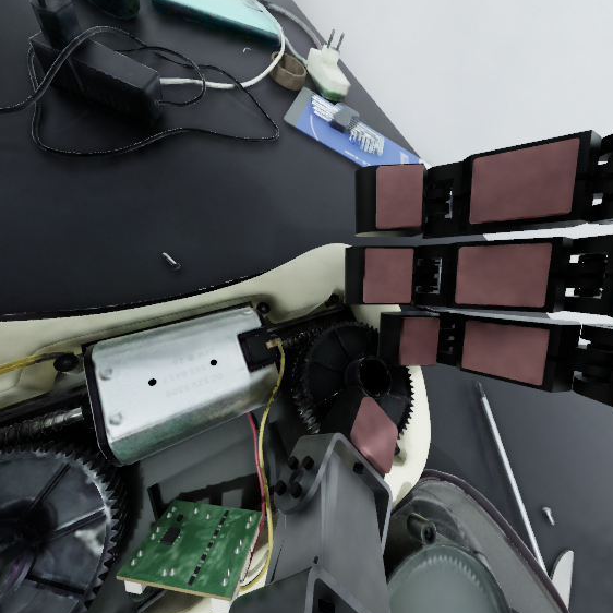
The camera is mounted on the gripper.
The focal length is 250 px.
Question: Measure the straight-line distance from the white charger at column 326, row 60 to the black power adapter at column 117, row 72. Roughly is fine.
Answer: 28cm

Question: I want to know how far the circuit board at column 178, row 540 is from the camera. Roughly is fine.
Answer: 9cm

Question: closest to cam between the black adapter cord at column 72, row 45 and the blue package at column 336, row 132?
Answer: The black adapter cord

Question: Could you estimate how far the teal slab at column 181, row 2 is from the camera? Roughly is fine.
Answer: 31cm

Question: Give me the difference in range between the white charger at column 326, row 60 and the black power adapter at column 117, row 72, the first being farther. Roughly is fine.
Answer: 15cm

